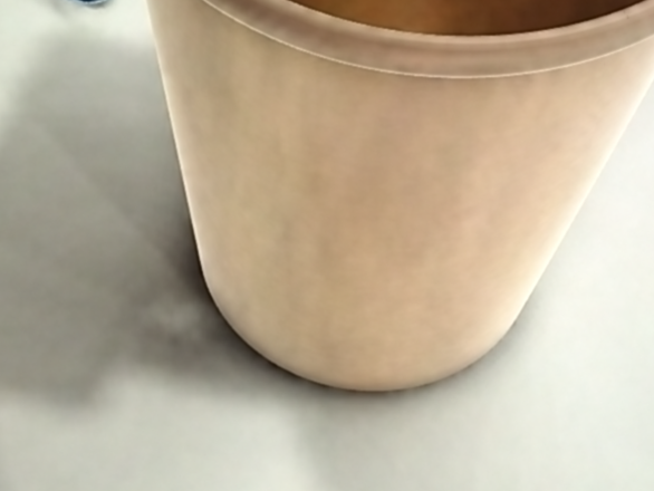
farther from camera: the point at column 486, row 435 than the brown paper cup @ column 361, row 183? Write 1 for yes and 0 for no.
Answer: 1
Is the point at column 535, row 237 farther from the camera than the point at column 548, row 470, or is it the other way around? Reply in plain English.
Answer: The point at column 548, row 470 is the farther one.
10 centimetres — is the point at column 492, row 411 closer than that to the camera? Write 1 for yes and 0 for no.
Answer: 0
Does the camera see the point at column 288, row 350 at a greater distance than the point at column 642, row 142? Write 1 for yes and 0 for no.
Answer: 0
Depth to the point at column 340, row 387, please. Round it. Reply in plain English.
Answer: Maybe 23 centimetres.
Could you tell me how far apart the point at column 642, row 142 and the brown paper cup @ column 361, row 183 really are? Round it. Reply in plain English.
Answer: About 10 centimetres apart.
